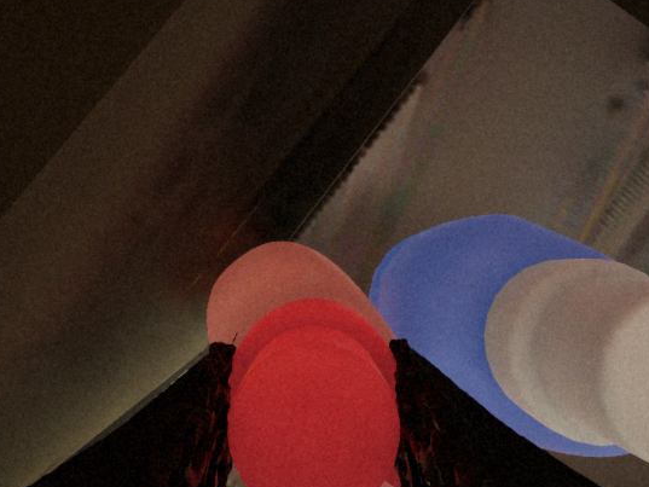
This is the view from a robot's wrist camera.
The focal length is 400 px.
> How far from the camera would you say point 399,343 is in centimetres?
Approximately 8.1 cm.
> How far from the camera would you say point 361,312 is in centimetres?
Approximately 9.7 cm.
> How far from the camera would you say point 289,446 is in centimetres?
Approximately 6.4 cm.
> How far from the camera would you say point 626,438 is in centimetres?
Approximately 8.8 cm.
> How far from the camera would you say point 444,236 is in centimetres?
Approximately 15.6 cm.
